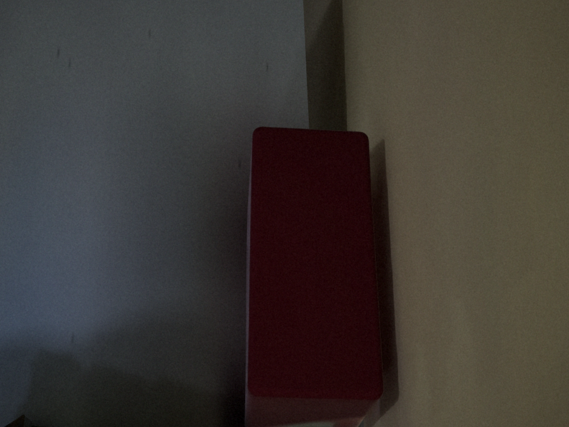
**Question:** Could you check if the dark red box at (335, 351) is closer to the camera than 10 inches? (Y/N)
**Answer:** N.

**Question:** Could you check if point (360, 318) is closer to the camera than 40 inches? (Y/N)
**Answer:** Y.

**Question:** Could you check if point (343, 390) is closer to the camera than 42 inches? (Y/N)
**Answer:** Y.

